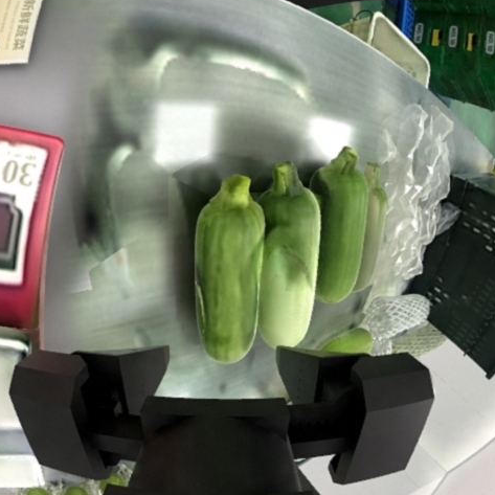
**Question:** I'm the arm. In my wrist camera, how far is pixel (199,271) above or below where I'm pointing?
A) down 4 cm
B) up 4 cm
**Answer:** B

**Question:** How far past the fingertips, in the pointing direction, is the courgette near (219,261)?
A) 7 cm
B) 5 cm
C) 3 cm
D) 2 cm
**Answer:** B

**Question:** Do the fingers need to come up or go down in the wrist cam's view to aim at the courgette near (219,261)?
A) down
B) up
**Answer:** B

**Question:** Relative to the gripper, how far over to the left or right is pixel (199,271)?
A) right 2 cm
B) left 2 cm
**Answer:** B

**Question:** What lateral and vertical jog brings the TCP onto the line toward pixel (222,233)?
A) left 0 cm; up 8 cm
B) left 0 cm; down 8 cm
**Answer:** A

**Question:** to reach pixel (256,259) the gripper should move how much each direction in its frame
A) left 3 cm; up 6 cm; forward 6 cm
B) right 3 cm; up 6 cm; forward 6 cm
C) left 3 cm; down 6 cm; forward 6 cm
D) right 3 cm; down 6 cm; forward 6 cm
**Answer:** B

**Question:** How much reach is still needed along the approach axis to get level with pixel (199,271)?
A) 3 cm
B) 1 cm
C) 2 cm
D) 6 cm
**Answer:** D

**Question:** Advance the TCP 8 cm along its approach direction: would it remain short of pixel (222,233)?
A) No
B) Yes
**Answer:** A

